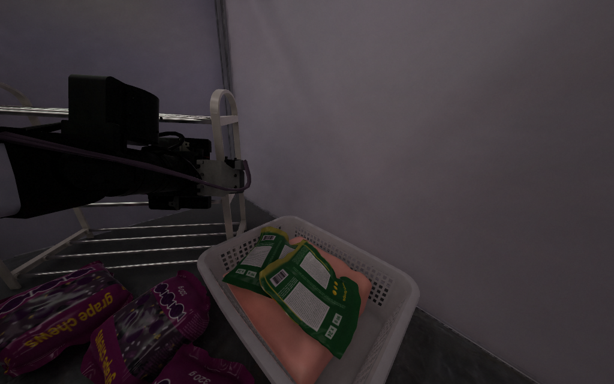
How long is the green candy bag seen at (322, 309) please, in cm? 16.5
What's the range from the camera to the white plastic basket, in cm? 24.5
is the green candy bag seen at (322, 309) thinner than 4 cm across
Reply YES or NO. NO.
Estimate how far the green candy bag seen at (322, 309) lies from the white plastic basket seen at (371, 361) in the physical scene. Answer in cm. 8.6
